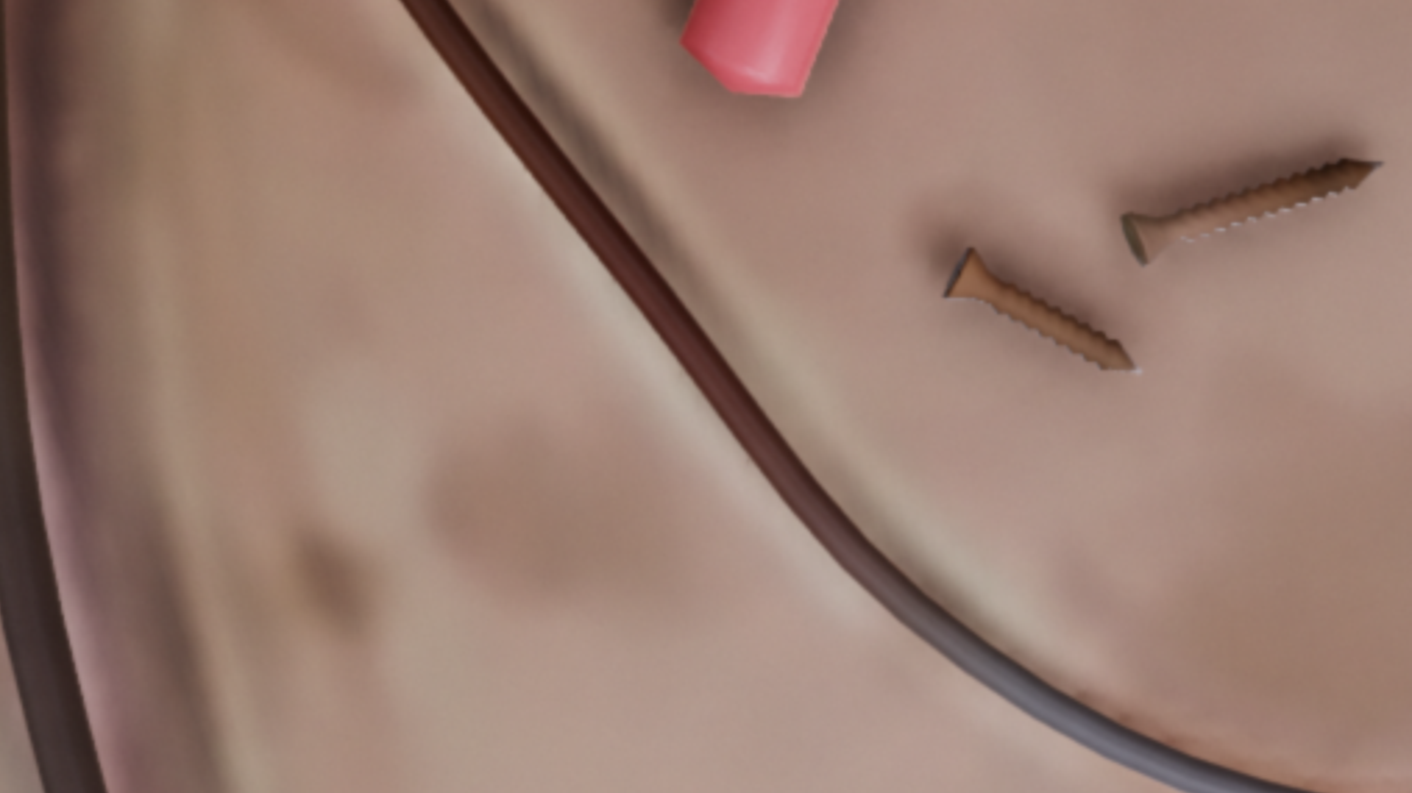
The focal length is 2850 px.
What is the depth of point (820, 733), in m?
0.295
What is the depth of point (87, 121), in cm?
28.1
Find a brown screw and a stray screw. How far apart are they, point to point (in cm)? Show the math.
Brown screw: at (1246, 204), depth ≈ 29.3 cm
Stray screw: at (1031, 310), depth ≈ 29.1 cm
Difference in the image plane ≈ 2.5 cm
Depth difference = 29.3 − 29.1 = 0.2 cm
Distance = √(difference in the image plane² + depth difference²) = √(2.5² + 0.2²) = 2.5 cm
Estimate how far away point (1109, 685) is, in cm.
29.9
